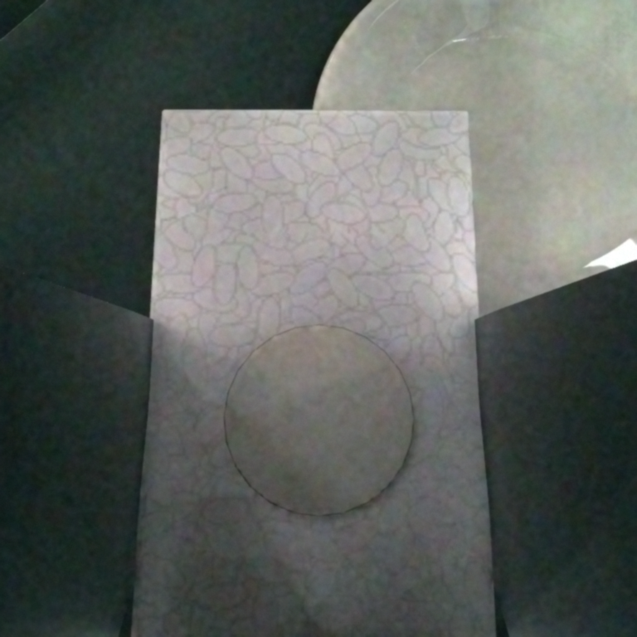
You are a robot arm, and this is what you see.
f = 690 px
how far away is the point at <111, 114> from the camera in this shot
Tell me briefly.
Looks like 6.6 inches.

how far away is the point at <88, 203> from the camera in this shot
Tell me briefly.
Looks like 6.4 inches.

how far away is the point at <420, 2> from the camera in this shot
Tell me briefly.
Looks like 6.5 inches.

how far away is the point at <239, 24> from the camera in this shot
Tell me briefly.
Looks like 6.8 inches.

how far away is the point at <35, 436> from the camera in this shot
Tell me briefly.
Looks like 1.7 inches.

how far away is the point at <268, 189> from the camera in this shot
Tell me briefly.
Looks like 2.9 inches.

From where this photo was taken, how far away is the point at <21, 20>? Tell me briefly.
It's about 6.9 inches away.

